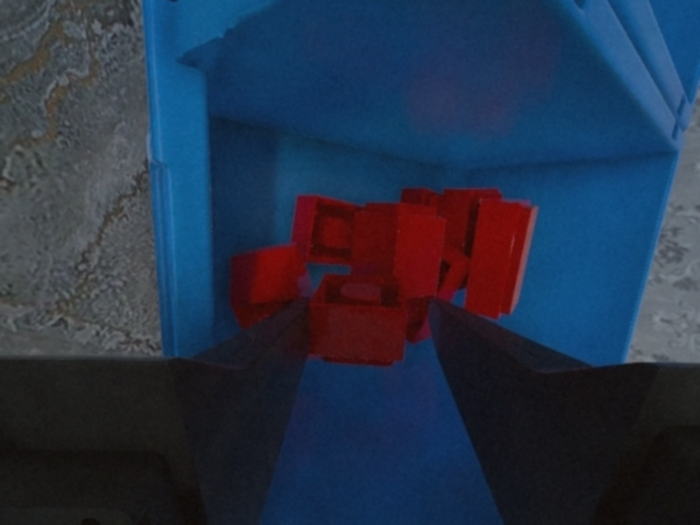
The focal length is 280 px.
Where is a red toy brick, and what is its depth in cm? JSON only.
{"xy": [498, 284], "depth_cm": 15.3}
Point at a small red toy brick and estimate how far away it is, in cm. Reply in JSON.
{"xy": [342, 325], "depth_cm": 9.3}
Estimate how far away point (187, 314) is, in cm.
8.6
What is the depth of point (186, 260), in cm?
8.3
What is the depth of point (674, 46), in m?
0.14
